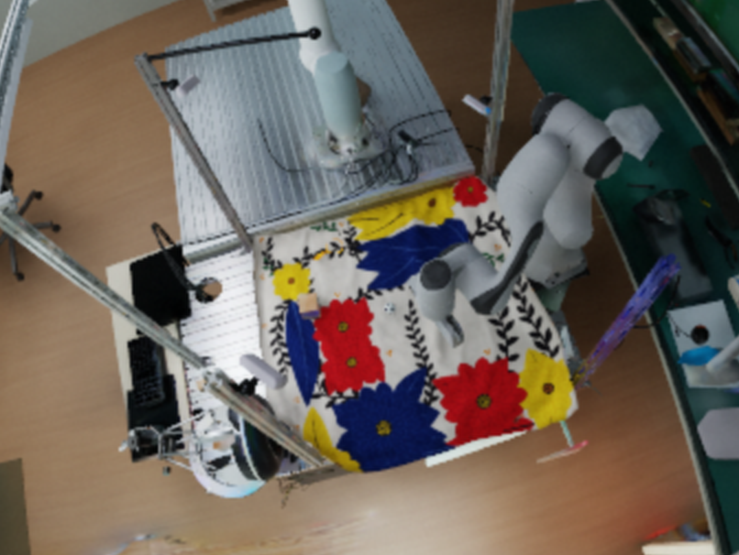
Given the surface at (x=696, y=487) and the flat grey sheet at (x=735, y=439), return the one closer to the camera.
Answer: flat grey sheet at (x=735, y=439)
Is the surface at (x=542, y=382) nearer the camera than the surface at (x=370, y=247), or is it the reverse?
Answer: surface at (x=542, y=382)
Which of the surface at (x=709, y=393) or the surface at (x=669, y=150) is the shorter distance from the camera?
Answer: surface at (x=709, y=393)
